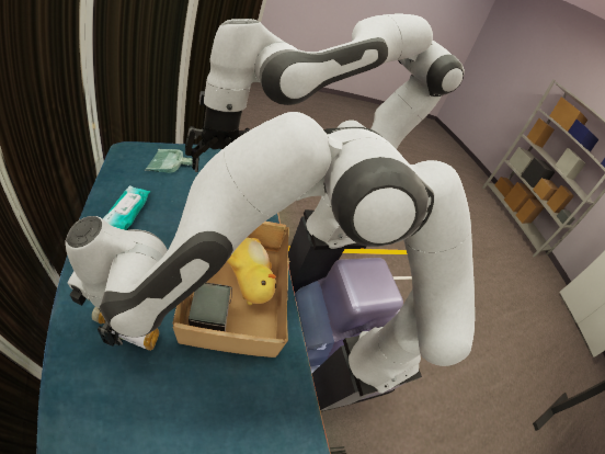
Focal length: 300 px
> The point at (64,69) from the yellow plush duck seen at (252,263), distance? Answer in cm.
106.9 cm
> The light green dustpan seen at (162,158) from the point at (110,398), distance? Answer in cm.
90.4 cm
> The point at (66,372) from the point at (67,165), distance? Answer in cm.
95.6 cm
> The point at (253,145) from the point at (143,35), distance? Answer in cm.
130.5 cm
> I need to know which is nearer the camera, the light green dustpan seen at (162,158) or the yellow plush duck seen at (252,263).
the yellow plush duck
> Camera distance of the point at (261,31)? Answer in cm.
46.1 cm
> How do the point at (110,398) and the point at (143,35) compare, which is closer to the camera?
the point at (110,398)
